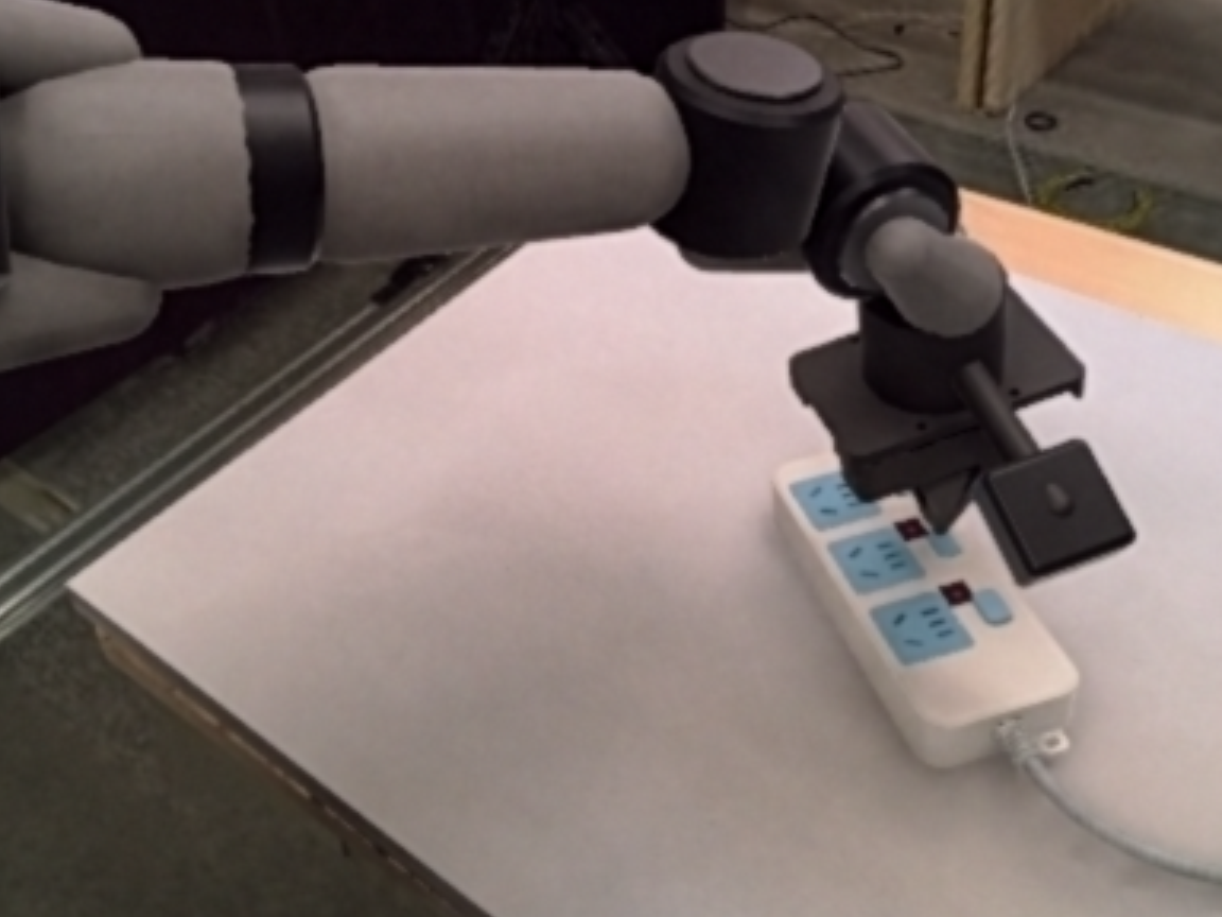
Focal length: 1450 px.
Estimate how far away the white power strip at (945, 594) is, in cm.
64.0
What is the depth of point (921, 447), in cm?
57.1
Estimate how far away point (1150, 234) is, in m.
1.956
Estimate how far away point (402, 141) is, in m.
0.432
